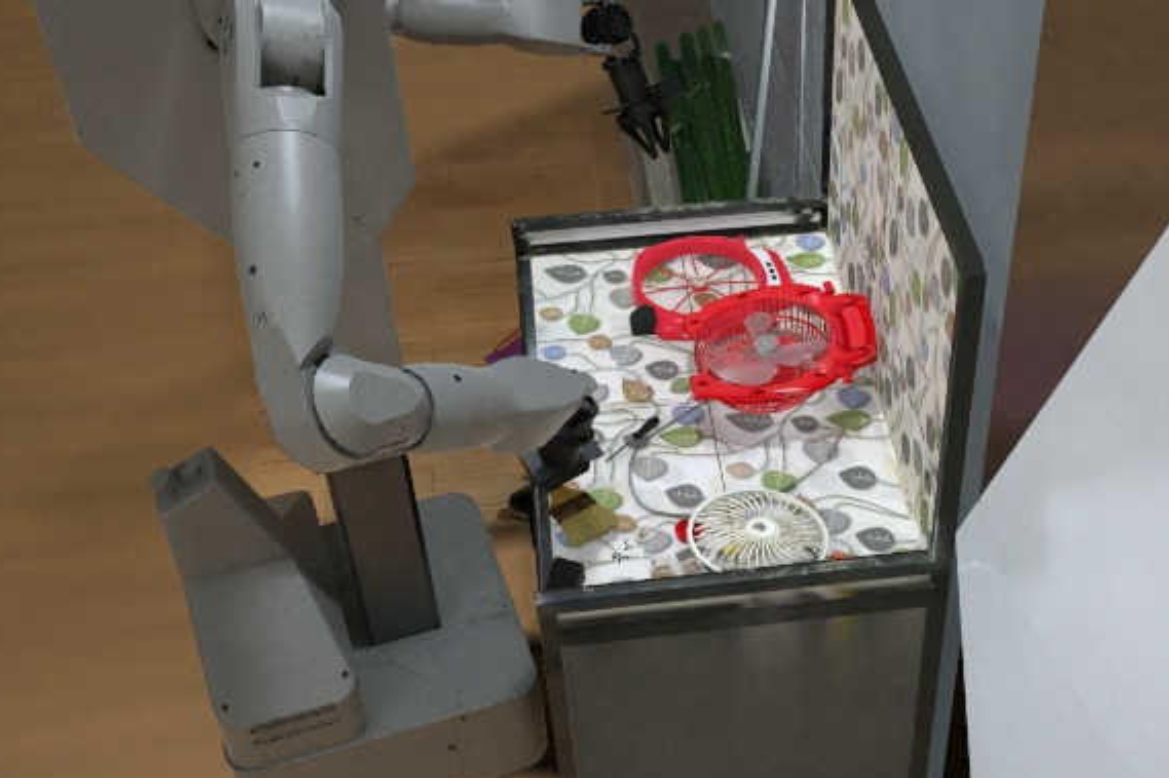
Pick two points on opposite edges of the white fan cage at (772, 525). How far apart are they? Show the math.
True size ~ 19.2 cm
Edges: (686, 534), (823, 520)
Apparent size = sqrt((823 - 686)**2 + (534 - 520)**2) = 138 px
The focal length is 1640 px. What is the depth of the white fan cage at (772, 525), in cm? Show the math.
Distance from the camera = focal length * true size / apparent size = 1640 * 19.2 / 138 = 228.2 cm
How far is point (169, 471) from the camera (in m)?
2.40
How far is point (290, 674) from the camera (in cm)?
248.9
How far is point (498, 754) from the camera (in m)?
2.70
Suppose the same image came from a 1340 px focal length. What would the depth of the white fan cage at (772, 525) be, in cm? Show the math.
Distance from the camera = focal length * true size / apparent size = 1340 * 19.2 / 138 = 186.4 cm
